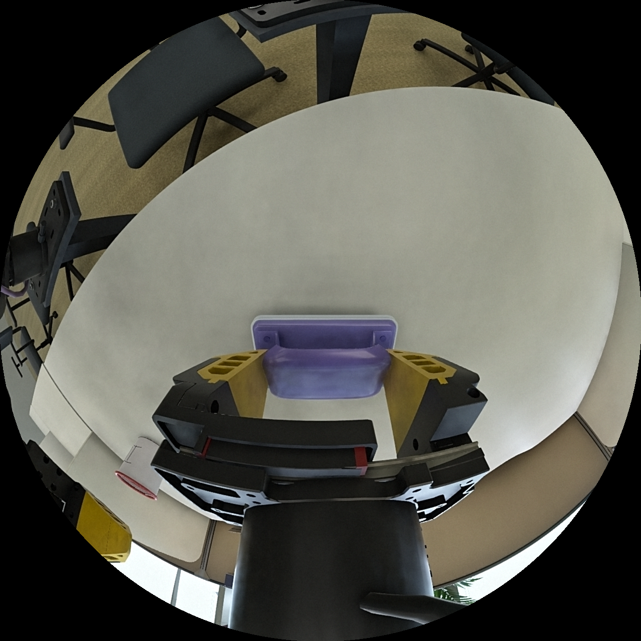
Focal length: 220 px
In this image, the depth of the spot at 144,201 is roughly 799 mm.
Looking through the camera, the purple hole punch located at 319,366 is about 113 mm away.
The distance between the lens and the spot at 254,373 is 108 mm.
